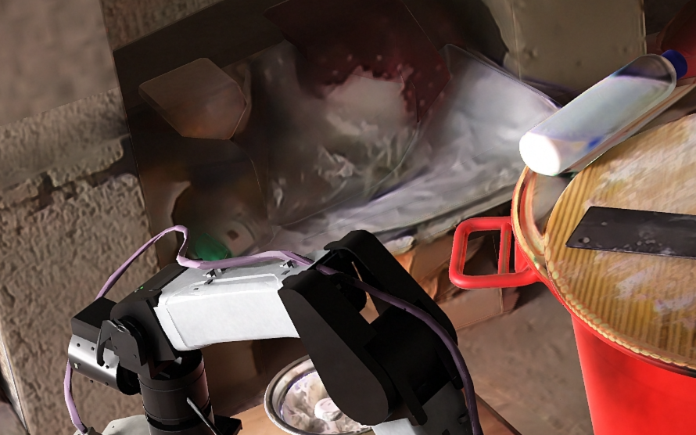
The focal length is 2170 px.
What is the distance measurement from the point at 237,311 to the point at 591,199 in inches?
17.25

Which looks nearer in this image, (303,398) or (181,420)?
(181,420)

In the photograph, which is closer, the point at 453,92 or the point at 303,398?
the point at 303,398

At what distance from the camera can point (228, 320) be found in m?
1.736

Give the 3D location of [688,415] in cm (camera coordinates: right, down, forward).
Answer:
(30.3, 17.6, 193.2)

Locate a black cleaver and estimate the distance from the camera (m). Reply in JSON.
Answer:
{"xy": [604, 225], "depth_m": 1.969}

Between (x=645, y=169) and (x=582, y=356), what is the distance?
187 mm

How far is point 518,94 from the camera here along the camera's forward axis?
274.5 cm

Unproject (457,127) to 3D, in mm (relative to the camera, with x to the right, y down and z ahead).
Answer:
(137, -112, 2726)

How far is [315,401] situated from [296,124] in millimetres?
534

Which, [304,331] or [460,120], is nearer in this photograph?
[304,331]

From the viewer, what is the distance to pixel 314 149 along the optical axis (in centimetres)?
263.5

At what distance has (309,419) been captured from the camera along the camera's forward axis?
2.171m

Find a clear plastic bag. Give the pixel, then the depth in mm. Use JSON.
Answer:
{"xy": [331, 125], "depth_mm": 2650}

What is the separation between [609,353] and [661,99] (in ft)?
1.020

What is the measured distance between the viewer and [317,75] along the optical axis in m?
2.665

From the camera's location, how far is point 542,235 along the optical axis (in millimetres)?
2010

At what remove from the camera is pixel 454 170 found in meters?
2.692

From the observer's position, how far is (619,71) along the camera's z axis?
7.031ft
